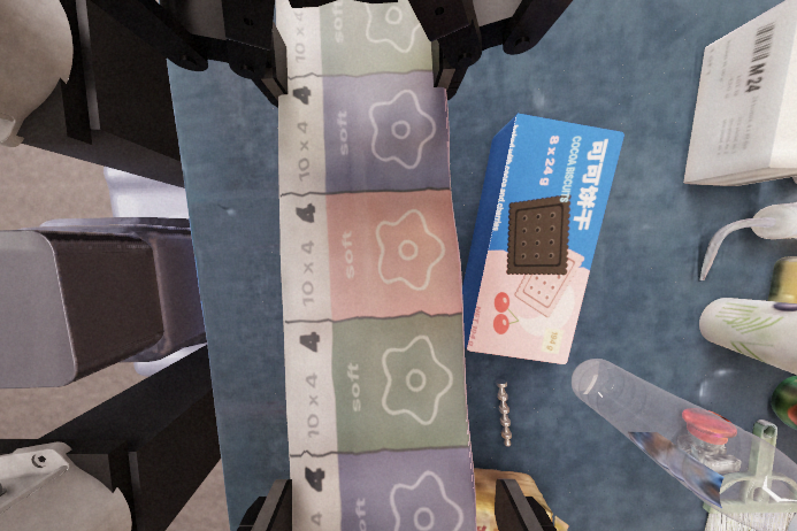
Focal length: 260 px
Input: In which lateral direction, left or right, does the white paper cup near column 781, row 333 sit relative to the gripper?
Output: right
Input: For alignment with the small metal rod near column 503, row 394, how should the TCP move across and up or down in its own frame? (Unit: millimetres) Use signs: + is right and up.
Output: [125, -63]
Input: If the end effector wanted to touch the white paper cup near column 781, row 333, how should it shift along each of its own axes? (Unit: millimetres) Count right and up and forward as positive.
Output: [339, 27, 114]
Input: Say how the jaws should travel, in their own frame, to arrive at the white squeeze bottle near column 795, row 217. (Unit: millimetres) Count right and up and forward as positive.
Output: [369, 128, 139]
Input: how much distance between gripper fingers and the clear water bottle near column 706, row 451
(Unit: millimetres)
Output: 214
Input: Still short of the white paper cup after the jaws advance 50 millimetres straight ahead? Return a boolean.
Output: true
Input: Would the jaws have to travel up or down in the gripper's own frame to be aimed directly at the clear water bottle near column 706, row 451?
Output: down
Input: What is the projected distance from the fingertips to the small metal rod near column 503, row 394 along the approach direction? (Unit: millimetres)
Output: 164
